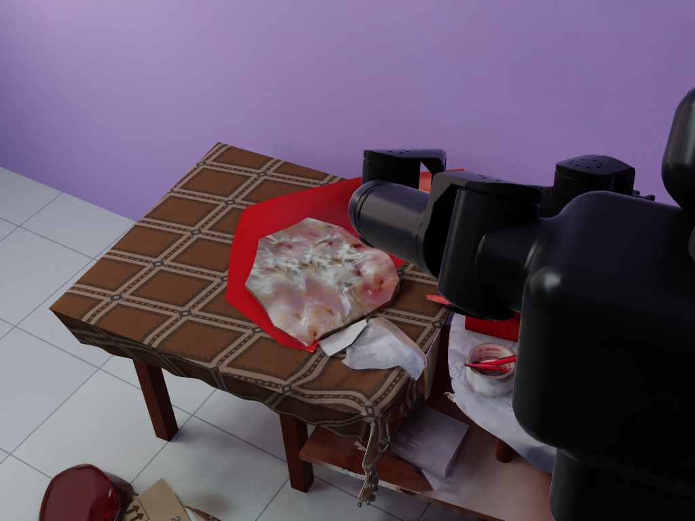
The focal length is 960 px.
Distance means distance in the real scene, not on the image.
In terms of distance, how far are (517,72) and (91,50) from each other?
1200 mm

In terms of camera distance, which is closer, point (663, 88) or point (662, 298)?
point (662, 298)

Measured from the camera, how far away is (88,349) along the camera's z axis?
248.7 centimetres

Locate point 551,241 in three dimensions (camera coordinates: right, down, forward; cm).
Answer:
(19.7, -1.8, 92.7)

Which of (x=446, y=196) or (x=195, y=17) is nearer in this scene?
(x=446, y=196)

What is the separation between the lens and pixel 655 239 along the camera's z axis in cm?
90.2

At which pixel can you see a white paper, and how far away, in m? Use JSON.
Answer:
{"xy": [343, 341], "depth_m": 1.736}

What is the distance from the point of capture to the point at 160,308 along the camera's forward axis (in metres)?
1.834

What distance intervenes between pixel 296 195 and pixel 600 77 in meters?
0.646

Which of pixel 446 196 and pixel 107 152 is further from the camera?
pixel 107 152

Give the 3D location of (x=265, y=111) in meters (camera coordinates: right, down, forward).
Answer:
(-0.192, -0.349, 2.251)

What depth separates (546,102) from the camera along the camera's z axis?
71.21 inches

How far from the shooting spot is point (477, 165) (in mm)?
1997

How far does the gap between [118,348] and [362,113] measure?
717 millimetres

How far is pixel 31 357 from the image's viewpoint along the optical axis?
2.477 m

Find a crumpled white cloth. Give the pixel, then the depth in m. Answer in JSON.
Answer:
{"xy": [386, 349], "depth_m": 1.705}

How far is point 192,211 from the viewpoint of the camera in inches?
80.53

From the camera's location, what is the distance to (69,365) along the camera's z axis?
2.448m

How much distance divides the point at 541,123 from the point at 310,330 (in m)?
0.596
